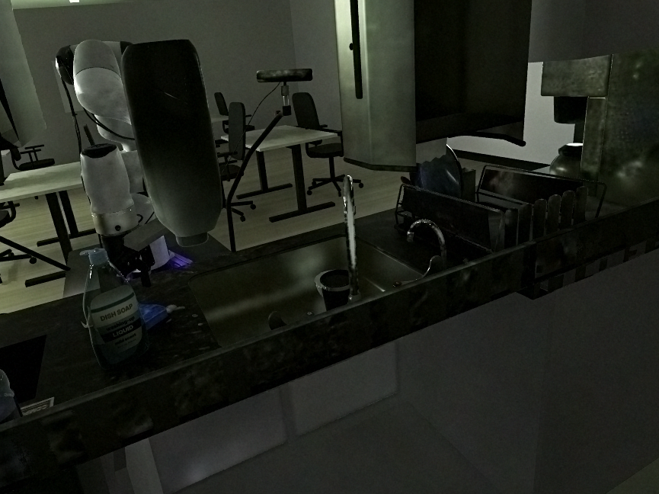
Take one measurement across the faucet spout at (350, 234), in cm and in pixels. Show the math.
True size ≈ 23.6 cm
Endpoints: (348, 175), (353, 295)
Size in the image = √((353 − 348)² + (295 − 175)²) = 120 px
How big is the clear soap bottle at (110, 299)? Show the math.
True size ≈ 23.8 cm
Endpoints: (97, 247), (126, 363)
Size in the image = √((126 − 97)² + (363 − 247)²) = 120 px
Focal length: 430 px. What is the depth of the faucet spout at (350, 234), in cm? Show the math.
Depth = focal length × true size ÷ size in the image = 430 × 23.6 ÷ 120 = 84.6 cm
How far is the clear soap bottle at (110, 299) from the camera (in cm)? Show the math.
Depth = focal length × true size ÷ size in the image = 430 × 23.8 ÷ 120 = 85.3 cm
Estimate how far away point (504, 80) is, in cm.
88.1
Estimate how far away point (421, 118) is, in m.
0.957
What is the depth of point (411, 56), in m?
0.687
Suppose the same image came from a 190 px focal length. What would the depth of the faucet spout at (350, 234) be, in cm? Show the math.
Depth = focal length × true size ÷ size in the image = 190 × 23.6 ÷ 120 = 37.4 cm
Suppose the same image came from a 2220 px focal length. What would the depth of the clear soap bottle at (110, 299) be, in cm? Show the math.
Depth = focal length × true size ÷ size in the image = 2220 × 23.8 ÷ 120 = 440.3 cm
